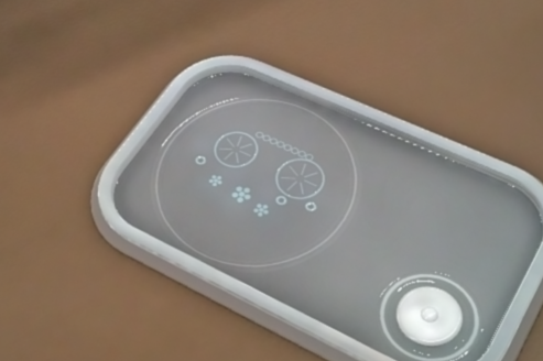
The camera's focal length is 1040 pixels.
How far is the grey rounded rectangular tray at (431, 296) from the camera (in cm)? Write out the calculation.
Physical size: about 19.3 cm
Edges: (137, 122), (535, 321)
Apparent size = sqrt((535 - 137)^2 + (321 - 122)^2) = 445 px
Depth = focal length * physical size / apparent size = 1040 * 19.3 / 445 = 45.1 cm
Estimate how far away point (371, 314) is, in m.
0.423
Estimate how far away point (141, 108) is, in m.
0.500
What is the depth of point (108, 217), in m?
0.455
